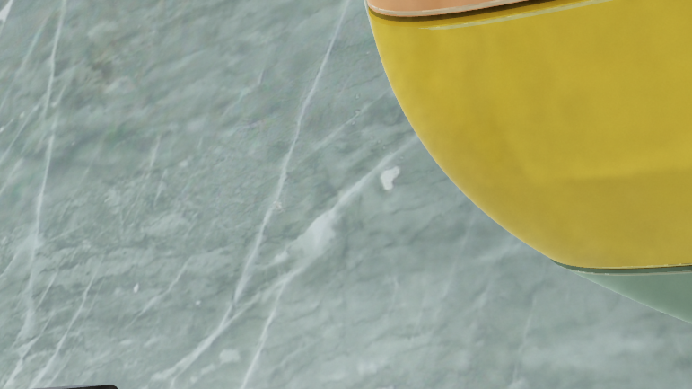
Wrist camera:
How should the jaws travel relative to themselves to get to point [446, 127]? 8 mm right, 1 mm up and 56 mm forward to reach point [446, 127].
Which is nearer the gripper, point [350, 1] or point [312, 338]? My pick is point [312, 338].
